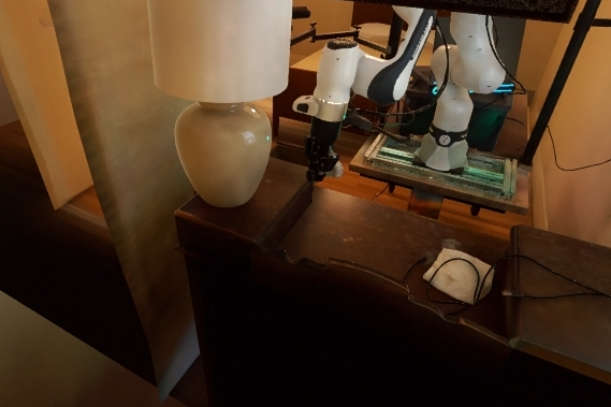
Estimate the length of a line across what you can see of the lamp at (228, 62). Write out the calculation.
Physical size ~ 27.4 cm
Endpoints: (153, 70), (288, 57)
Apparent size = sqrt((288 - 153)**2 + (70 - 57)**2) = 136 px
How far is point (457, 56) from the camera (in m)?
1.18
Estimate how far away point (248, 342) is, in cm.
111.6
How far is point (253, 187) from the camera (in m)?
0.95
